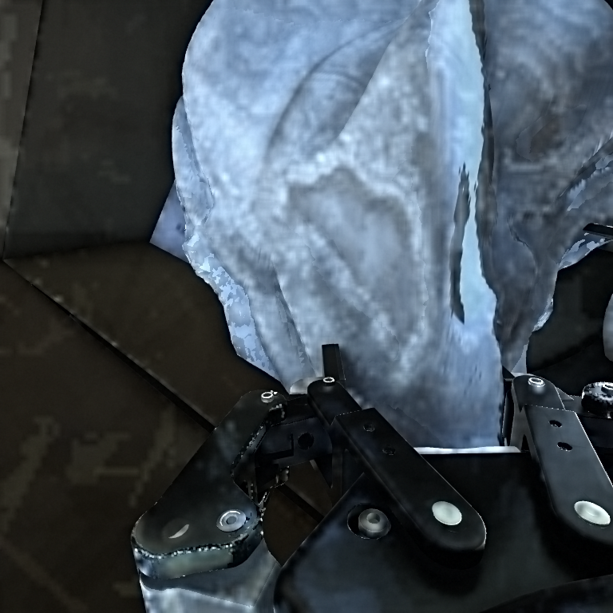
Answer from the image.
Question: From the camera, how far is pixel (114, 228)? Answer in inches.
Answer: 9.4 inches, roughly.

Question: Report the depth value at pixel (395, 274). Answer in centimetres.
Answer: Around 13.1 centimetres.

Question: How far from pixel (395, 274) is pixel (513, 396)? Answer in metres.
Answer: I get 0.052 metres.

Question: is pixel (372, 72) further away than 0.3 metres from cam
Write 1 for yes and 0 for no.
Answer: 0

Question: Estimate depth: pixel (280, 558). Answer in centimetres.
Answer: Roughly 13.7 centimetres.

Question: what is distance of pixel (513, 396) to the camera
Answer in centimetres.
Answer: Roughly 11.7 centimetres.

